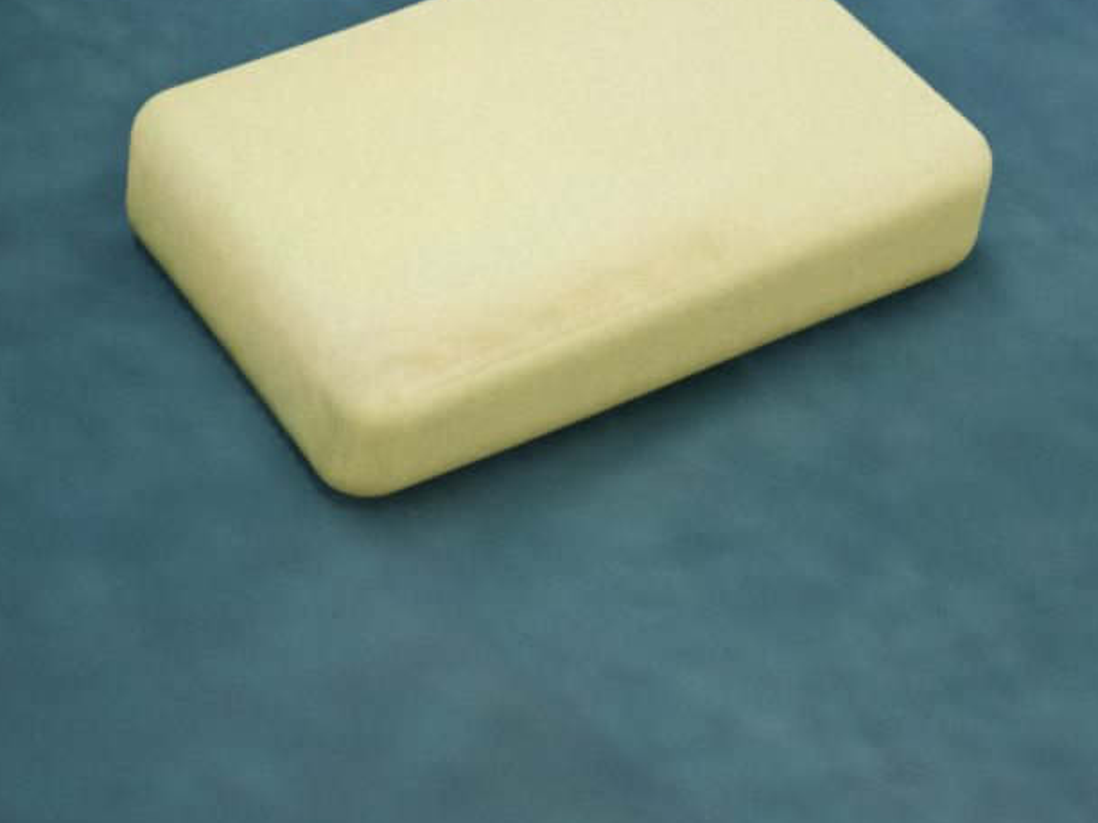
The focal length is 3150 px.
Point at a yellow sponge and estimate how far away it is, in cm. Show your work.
Location: (478, 208)
Edge pixels: (202, 320), (896, 56)
Span in the image = sqrt((896 - 202)**2 + (320 - 56)**2) = 743 px
Real span ~ 10.1 cm
Depth = focal length * real span / span in the image = 3150 * 10.1 / 743 = 42.8 cm
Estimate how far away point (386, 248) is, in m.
0.403
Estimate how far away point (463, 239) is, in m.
0.405
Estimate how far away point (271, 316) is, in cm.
39.8
